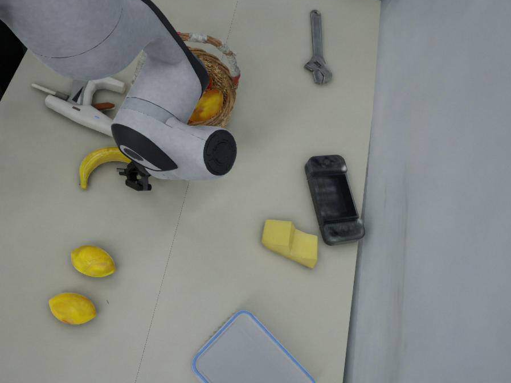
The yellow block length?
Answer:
It comes to about 12.0 centimeters.
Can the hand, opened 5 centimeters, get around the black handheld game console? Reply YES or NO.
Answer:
NO
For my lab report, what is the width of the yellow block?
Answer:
Approximately 6.0 centimeters.
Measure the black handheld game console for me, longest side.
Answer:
20.8 centimeters, roughly.
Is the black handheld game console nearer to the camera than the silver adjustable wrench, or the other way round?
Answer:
The black handheld game console, it seems.
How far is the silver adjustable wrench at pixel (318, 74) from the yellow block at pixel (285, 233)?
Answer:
They're about 45.4 centimeters apart.
